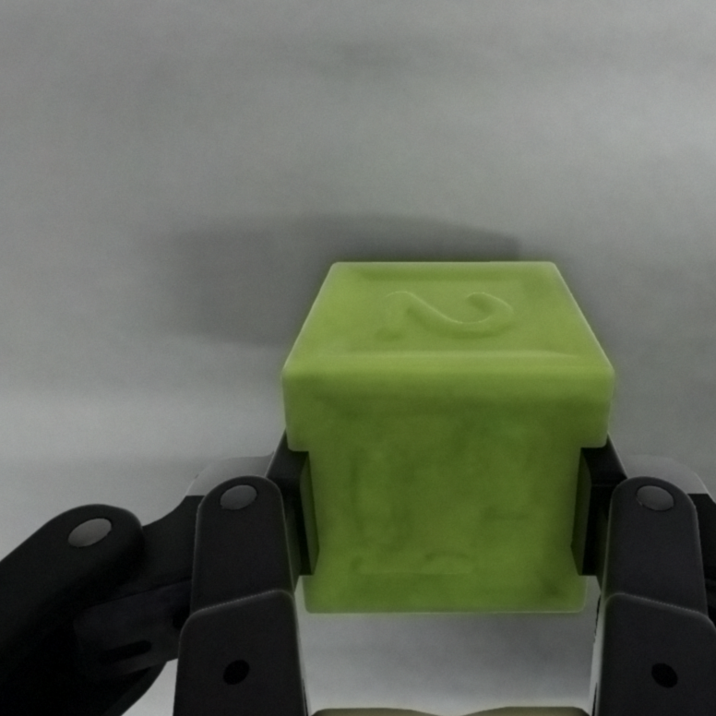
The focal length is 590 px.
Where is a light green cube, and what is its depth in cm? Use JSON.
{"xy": [451, 395], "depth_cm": 9.6}
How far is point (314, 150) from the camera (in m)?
0.150
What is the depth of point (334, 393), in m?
0.096
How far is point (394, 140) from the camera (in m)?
0.149
